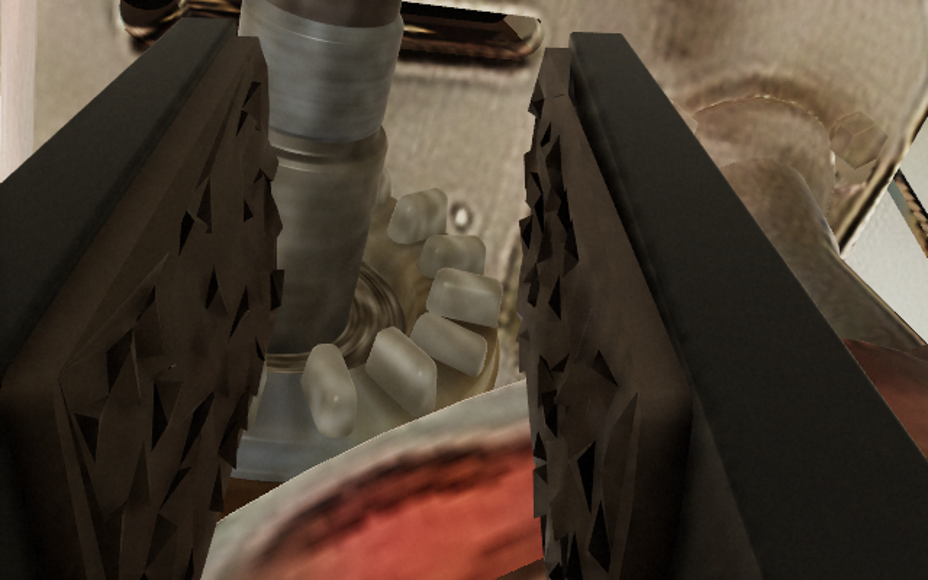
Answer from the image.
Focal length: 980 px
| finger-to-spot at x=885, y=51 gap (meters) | 0.29 |
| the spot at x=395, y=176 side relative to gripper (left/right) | left |
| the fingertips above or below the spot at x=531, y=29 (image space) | below |
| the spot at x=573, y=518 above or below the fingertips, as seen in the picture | below |
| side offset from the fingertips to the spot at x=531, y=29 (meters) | 0.03 right |
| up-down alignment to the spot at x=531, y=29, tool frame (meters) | 0.04 down |
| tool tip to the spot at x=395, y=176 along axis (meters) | 0.18 |
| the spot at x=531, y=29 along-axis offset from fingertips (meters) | 0.20 |
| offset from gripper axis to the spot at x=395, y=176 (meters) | 0.01 left, 0.08 down |
